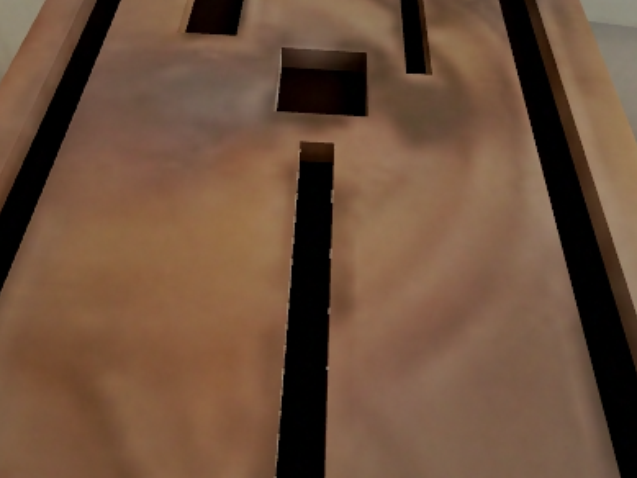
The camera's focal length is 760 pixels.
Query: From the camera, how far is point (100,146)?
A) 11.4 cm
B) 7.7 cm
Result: B)
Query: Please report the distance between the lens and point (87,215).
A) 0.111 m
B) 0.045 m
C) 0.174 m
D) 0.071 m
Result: D)
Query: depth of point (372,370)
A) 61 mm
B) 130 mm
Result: A)
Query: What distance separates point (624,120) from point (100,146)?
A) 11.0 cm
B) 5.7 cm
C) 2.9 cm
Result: B)
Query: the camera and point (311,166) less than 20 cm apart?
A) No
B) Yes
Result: B)
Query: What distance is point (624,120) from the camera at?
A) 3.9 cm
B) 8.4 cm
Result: B)
